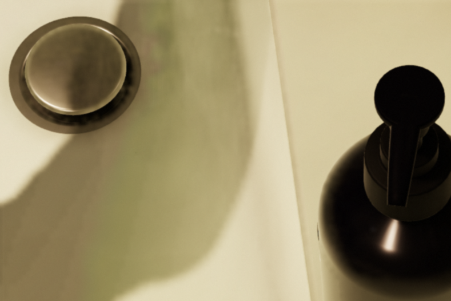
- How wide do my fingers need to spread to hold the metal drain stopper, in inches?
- approx. 2.5 inches
